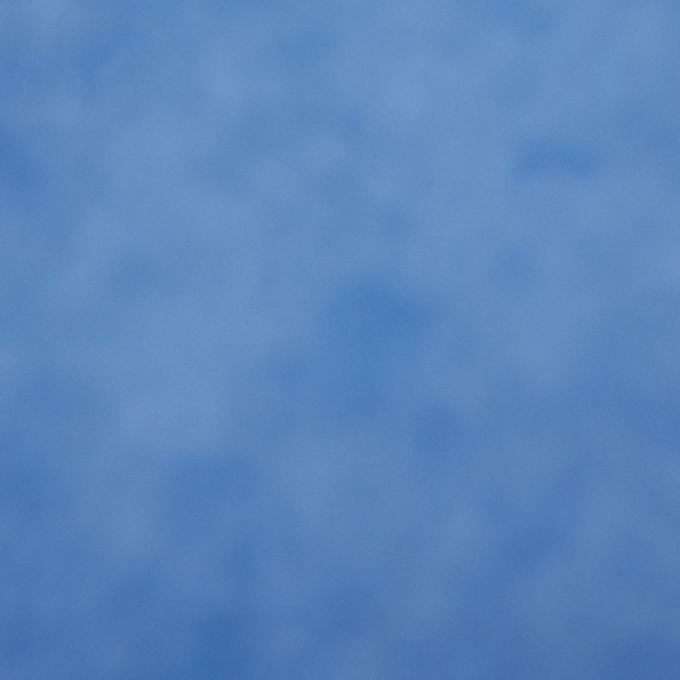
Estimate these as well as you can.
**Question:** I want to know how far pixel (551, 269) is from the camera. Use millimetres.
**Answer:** 39 mm

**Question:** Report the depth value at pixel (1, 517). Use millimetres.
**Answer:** 37 mm

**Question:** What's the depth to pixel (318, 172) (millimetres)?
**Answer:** 41 mm

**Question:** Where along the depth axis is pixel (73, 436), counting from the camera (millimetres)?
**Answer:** 38 mm

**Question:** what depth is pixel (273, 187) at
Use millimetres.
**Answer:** 41 mm

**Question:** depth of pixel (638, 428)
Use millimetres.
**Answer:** 37 mm

